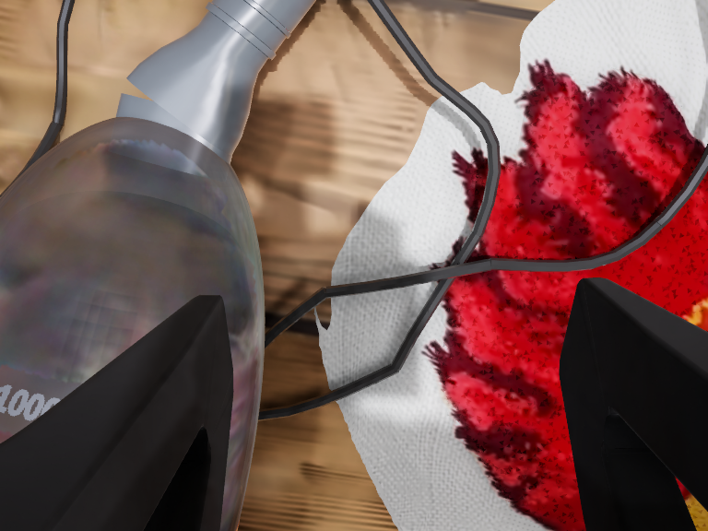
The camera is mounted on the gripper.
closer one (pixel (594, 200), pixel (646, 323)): pixel (646, 323)
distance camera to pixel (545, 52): 0.33m
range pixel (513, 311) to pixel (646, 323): 0.27m
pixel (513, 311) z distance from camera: 0.33m
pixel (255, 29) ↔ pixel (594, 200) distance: 0.17m
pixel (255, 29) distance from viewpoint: 0.27m
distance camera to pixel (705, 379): 0.05m
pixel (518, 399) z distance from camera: 0.33m
